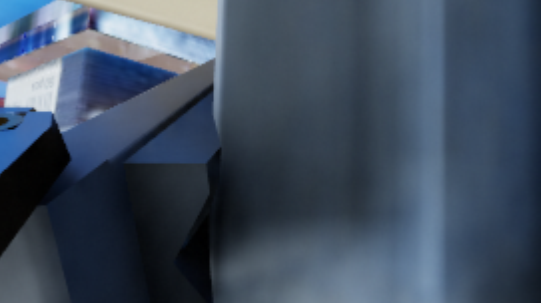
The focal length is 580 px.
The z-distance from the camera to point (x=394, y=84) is 5.1 cm.
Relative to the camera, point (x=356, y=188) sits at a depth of 5.0 cm.
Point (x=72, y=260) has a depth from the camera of 4.9 cm.
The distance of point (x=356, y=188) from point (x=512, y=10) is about 2.2 cm.
